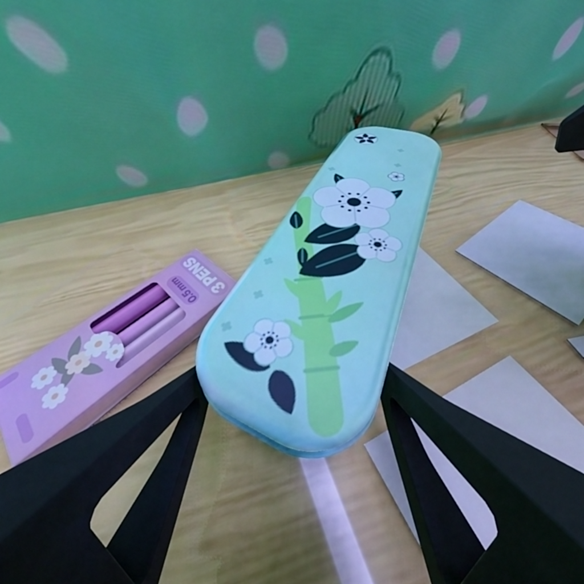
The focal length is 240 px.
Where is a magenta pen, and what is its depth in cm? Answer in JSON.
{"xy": [128, 314], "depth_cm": 16.5}
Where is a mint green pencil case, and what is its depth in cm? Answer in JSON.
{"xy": [315, 362], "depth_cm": 8.5}
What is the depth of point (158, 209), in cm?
25.5
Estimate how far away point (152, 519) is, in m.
0.07
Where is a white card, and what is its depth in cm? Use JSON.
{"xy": [552, 255], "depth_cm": 19.7}
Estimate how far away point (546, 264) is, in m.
0.19
